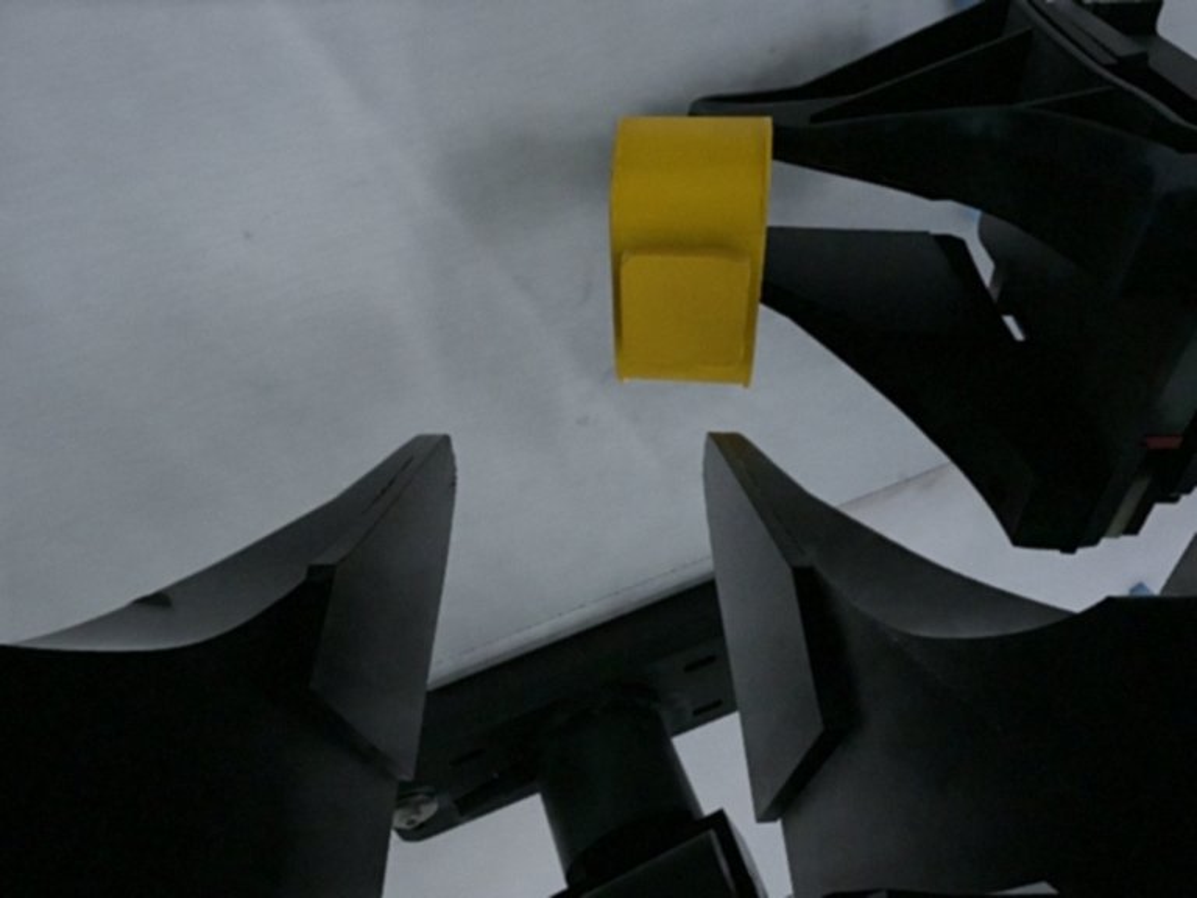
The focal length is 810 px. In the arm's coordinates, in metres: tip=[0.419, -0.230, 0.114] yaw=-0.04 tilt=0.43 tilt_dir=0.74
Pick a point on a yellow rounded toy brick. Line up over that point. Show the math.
Yellow rounded toy brick: pixel (695, 239)
Going straight down, the gripper lands at: (451, 189)
Error right in the picture ≈ 0.037 m
Error up in the picture ≈ 0.015 m (as if seen from straight overhead; perspective puts the point's pixel below the landing spot)
Picture right, in the arm's axes = (cos(yaw), sin(yaw)) = (cos(-0.04), sin(-0.04)) = (0.999, -0.040)
Picture up, in the arm's axes = (-sin(yaw), cos(yaw)) = (0.040, 0.999)
Move = error right × picture right + error up × picture up = 0.037 × (0.999, -0.040) + 0.015 × (0.040, 0.999) = (0.038, 0.014) m
Target = tip + move = (0.419, -0.230) + (0.038, 0.014) = (0.457, -0.216) m
Length of the move = √(0.038² + 0.014²) = 0.040 m
Lined up to begin with (within 0.02 m)? 0.040 ≥ 0.02, so no
